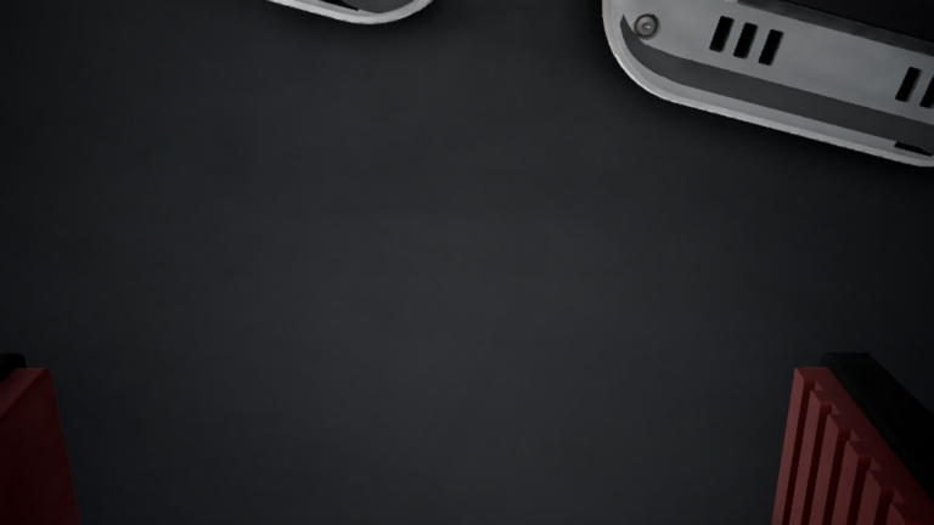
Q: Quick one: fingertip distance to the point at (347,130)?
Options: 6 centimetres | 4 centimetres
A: 6 centimetres
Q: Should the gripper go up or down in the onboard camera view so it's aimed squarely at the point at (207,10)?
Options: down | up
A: up
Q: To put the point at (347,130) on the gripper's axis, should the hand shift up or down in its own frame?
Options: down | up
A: up
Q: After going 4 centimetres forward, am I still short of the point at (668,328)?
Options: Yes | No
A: Yes
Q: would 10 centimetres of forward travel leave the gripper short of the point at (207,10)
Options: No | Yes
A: No
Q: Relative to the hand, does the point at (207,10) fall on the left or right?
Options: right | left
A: left
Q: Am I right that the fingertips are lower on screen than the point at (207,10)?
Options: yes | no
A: yes
